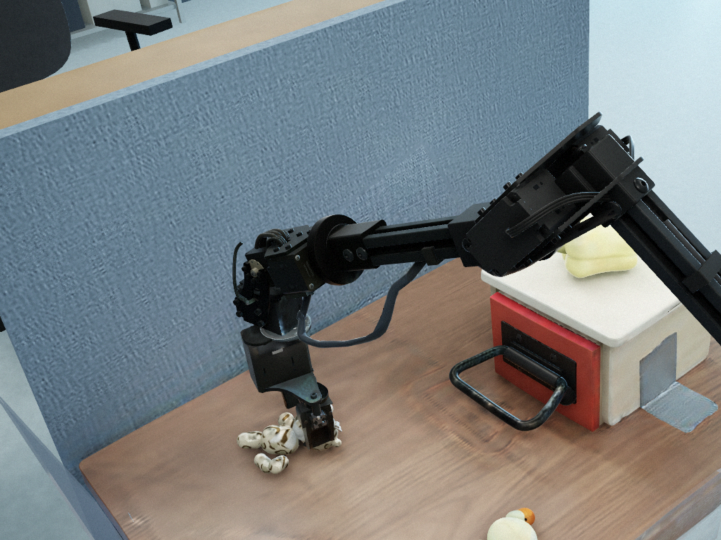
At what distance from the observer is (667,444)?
2.290ft

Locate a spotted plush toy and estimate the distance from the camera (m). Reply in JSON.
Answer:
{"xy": [275, 440], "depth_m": 0.733}

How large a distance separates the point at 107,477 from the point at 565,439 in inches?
15.52

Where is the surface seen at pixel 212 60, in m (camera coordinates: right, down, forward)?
(-0.126, -0.179, 0.734)

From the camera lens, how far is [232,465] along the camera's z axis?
0.743 meters

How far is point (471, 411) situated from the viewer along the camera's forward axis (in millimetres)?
762

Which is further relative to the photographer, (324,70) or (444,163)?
(444,163)

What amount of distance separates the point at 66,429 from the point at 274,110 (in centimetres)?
33.7

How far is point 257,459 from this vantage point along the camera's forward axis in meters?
0.730

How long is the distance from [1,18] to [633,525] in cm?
214.2

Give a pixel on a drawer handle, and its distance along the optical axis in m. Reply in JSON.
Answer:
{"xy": [569, 372], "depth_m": 0.707}

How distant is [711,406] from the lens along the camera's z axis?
728mm

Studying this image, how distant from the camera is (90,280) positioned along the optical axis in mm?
721

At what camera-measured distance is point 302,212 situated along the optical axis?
833mm

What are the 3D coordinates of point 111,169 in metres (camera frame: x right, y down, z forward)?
(-0.201, -0.082, 0.697)

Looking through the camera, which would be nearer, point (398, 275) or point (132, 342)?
point (132, 342)

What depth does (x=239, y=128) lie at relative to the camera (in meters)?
0.757

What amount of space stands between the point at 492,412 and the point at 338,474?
138 millimetres

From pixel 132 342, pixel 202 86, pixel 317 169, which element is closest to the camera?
pixel 202 86
